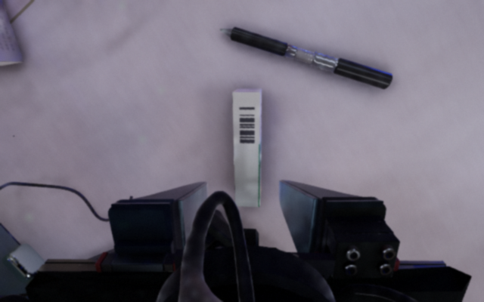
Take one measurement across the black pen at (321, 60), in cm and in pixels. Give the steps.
Physical size ≈ 12.9 cm
Edges: (220, 29), (390, 82)
Apparent size = √((390 - 220)² + (82 - 29)²) = 178 px
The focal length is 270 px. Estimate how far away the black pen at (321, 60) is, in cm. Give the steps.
Depth = focal length × physical size / apparent size = 270 × 12.9 / 178 = 19.6 cm
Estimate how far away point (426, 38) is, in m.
0.190
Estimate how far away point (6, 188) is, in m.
0.274
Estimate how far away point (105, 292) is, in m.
0.102
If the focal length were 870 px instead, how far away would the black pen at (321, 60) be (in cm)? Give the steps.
Depth = focal length × physical size / apparent size = 870 × 12.9 / 178 = 63.1 cm
